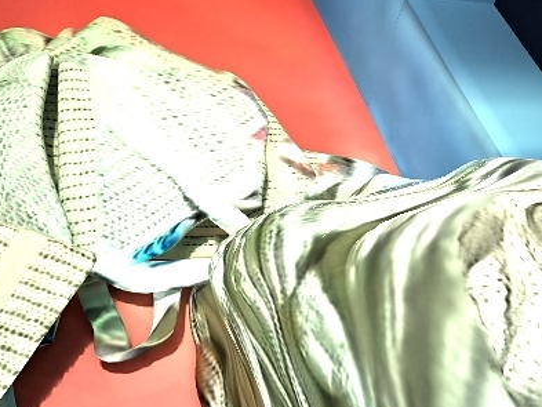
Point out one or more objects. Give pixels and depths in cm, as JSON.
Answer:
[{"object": "draped knitted fabric", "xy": [293, 290], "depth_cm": 56.9}]

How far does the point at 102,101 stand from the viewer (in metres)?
0.948

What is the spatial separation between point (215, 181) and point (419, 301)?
0.541 m

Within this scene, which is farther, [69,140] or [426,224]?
[69,140]

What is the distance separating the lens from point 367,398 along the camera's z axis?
1.443ft

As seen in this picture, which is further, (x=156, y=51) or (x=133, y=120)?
(x=156, y=51)

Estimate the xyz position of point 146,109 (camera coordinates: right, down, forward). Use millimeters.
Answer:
(-181, -151, 966)

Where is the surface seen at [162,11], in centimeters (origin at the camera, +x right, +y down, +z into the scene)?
(-21.1, -41.5, 128.7)

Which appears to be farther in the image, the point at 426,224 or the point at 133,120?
the point at 133,120

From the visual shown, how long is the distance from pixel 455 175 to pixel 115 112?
54.5cm

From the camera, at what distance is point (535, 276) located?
0.323 meters

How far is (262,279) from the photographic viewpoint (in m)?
0.600

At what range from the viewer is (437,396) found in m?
0.345

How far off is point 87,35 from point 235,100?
0.257m

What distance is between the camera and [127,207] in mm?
861

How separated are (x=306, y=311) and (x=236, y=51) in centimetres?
83.1

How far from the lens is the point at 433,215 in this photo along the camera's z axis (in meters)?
0.414

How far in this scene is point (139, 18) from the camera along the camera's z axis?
4.127ft
